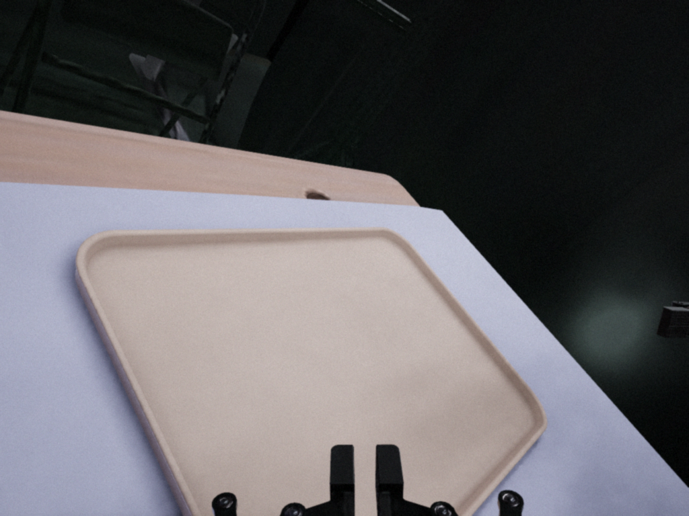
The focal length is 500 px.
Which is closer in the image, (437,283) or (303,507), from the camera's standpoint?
(303,507)

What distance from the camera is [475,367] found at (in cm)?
48.6

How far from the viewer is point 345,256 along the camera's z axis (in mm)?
486

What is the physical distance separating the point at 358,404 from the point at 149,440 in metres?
0.15

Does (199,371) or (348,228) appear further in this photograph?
(348,228)

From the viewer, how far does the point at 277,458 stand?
0.28 metres

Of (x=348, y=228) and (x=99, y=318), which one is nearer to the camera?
(x=99, y=318)

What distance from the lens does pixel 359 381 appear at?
368 mm

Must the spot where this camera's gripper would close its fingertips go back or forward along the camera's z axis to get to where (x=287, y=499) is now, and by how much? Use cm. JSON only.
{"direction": "forward", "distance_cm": 9.1}

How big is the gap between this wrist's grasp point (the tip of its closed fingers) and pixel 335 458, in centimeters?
1.5

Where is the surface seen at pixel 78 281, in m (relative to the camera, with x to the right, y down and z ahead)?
(-0.151, 0.014, 0.281)

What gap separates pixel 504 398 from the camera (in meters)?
0.48

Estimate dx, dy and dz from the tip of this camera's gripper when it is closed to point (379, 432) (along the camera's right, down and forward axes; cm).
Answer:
(1.7, 4.8, 16.9)

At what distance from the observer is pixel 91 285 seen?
27.2cm

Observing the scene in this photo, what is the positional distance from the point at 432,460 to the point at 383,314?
0.455 ft

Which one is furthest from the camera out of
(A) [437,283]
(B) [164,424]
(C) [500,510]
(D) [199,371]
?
(A) [437,283]

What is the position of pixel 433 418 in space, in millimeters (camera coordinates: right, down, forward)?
(70, 127, 390)

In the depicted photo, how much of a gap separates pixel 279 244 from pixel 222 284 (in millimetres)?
88

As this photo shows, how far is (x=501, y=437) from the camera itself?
0.43m

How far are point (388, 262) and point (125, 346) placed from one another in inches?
12.28

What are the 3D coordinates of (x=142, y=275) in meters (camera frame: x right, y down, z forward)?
(-0.128, 0.011, 0.315)

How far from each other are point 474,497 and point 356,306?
0.17m

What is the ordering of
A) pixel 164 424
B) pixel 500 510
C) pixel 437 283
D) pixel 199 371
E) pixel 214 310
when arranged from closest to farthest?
1. pixel 500 510
2. pixel 164 424
3. pixel 199 371
4. pixel 214 310
5. pixel 437 283

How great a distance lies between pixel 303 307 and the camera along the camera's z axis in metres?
0.39

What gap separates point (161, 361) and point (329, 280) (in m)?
0.19

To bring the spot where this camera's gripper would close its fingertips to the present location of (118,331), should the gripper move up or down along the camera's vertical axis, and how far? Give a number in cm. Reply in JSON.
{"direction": "up", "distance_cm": 3.2}

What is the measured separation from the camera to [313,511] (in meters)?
0.15
